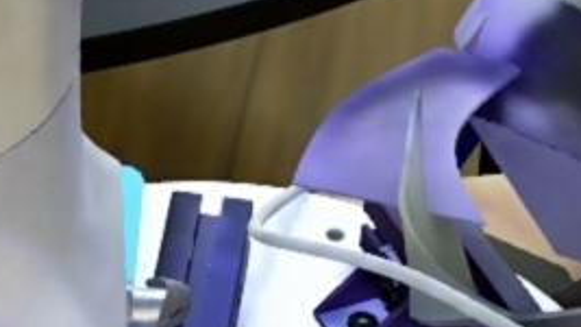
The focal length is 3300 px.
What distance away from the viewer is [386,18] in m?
2.441

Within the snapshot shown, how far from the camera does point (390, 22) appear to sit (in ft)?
7.996

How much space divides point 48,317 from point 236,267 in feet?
0.627

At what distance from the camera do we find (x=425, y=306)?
2.945 ft

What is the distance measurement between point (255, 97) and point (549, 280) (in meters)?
1.338

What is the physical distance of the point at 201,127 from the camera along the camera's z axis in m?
2.334

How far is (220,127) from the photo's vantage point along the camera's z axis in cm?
233.5

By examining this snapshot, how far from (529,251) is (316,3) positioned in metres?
0.220

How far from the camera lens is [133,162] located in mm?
2301

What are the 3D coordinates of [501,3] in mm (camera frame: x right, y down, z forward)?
(61, -47, 960)

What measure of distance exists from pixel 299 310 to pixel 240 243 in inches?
1.25

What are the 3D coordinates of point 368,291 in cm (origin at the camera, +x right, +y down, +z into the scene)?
(2.4, 3.9, 100.2)

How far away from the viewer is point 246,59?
2.393 metres

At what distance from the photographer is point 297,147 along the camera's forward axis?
2.326m

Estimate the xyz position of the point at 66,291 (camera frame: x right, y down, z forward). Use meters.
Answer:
(-0.054, 0.031, 0.798)

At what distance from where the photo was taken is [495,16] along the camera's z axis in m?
0.963
